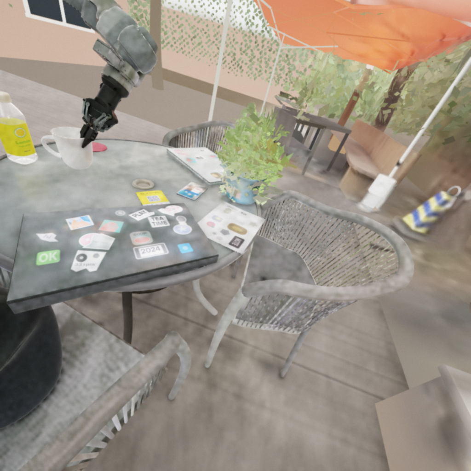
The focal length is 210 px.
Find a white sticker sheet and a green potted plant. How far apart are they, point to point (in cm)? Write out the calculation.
White sticker sheet: pixel (227, 221), depth ≈ 66.9 cm
Green potted plant: pixel (248, 144), depth ≈ 66.2 cm
Offset across the image ≈ 24.8 cm
Depth offset = 66.9 - 66.2 = 0.7 cm
Distance = √(offset across the image² + depth offset²) = √(24.8² + 0.7²) = 24.8 cm
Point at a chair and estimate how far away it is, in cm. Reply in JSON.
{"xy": [288, 281], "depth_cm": 58.2}
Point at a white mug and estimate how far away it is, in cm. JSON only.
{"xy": [64, 137], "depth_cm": 56.3}
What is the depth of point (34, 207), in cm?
51.7
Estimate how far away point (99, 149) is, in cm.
82.1
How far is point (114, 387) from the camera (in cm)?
30.8
